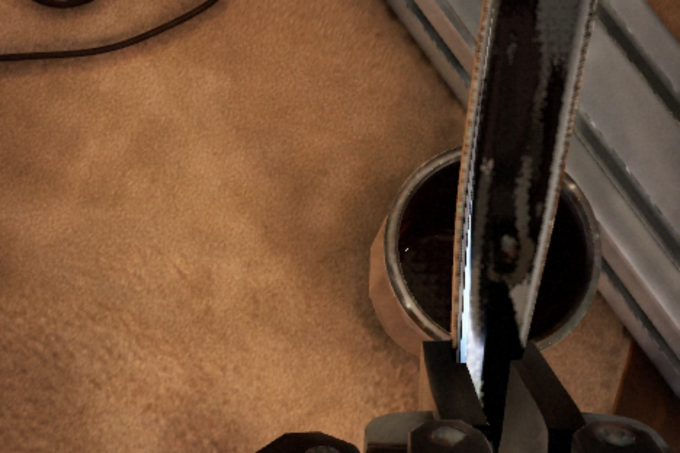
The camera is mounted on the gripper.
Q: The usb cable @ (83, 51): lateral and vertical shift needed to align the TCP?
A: Left by 13.7 cm / up by 5.5 cm.
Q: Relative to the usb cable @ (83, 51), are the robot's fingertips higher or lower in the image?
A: Lower.
